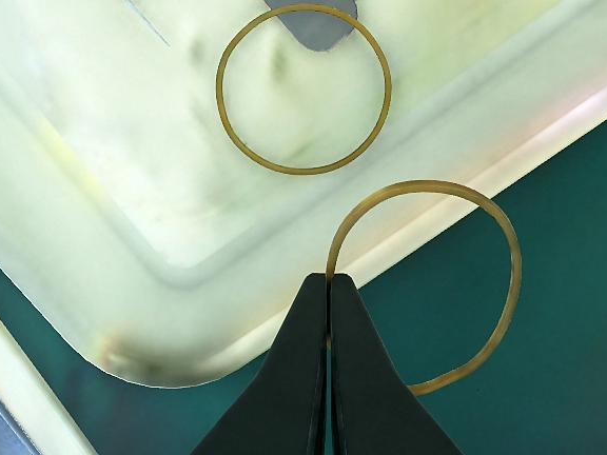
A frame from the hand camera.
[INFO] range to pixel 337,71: 6.9 inches
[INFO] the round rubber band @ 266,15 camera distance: 6.6 inches
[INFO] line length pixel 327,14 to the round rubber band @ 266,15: 0.6 inches
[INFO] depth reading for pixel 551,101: 6.2 inches
